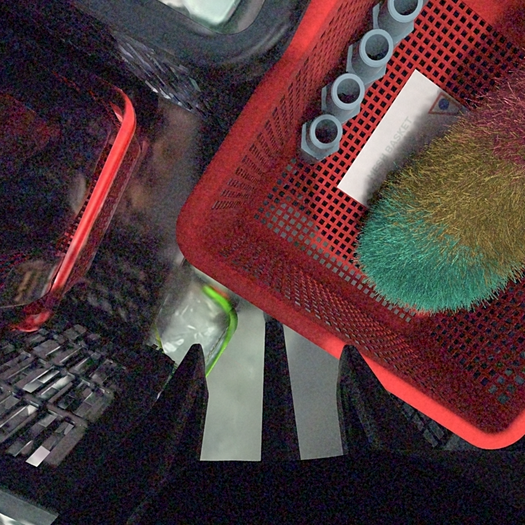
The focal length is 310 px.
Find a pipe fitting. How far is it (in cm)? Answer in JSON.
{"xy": [317, 149], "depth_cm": 24.1}
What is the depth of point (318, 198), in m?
0.307
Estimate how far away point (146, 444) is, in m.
0.077
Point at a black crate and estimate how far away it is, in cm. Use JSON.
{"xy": [242, 65], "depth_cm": 14.6}
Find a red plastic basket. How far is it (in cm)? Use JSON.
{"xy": [76, 268], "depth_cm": 35.6}
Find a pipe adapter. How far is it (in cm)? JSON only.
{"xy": [372, 44], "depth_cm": 23.2}
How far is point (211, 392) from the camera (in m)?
1.009
